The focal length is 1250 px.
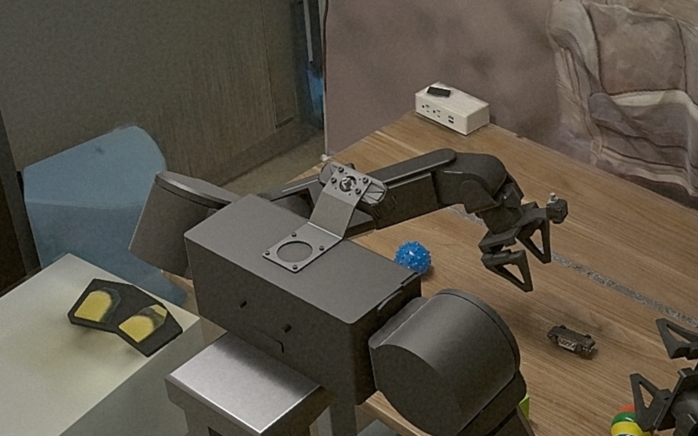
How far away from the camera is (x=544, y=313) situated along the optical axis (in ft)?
6.71

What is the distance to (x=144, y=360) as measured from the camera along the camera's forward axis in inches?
113.33

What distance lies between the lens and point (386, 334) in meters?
1.31

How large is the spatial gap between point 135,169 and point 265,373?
81.11 inches

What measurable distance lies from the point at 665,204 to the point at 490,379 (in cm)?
110.0

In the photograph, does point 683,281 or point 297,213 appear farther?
point 683,281

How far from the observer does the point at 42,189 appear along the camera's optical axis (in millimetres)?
3334

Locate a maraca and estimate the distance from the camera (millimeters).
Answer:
[624,421], 1764 millimeters

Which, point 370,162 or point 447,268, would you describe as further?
point 370,162

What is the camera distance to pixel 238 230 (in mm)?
1428

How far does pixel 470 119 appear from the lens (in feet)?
8.15

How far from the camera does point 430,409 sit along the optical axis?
1.28 metres

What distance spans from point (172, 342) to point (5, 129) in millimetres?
905

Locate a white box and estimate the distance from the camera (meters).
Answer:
[447, 112], 2.505 meters

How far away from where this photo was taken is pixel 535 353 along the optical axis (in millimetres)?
1970

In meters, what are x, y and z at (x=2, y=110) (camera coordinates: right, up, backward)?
(-0.944, 0.293, -3.398)

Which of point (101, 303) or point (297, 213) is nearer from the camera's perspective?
point (297, 213)

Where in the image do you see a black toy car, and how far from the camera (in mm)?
[584, 346], 1942 mm

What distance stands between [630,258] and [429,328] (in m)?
0.97

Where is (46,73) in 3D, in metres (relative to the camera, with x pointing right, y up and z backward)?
(-0.839, 0.399, -3.459)
